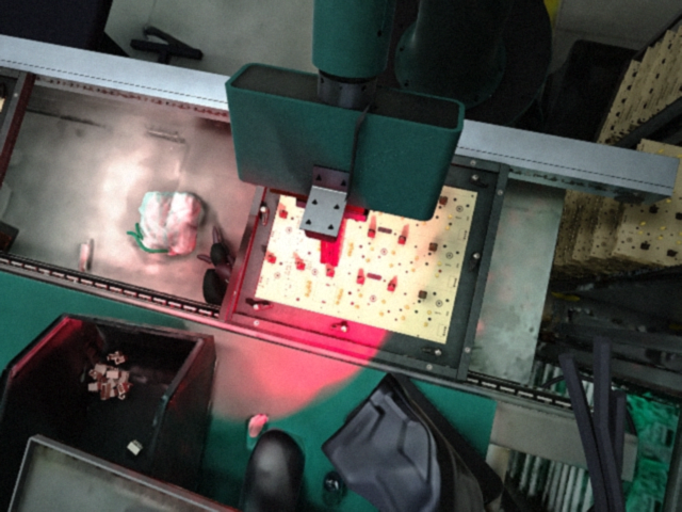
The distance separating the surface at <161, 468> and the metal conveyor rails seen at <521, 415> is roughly 343 millimeters.
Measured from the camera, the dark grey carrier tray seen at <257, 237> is 479 millimeters away.
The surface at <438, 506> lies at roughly 255 millimeters from the camera.
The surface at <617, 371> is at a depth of 596 millimeters.
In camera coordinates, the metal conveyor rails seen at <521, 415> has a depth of 429 millimeters.
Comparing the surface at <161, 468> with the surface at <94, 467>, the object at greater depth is the surface at <161, 468>.
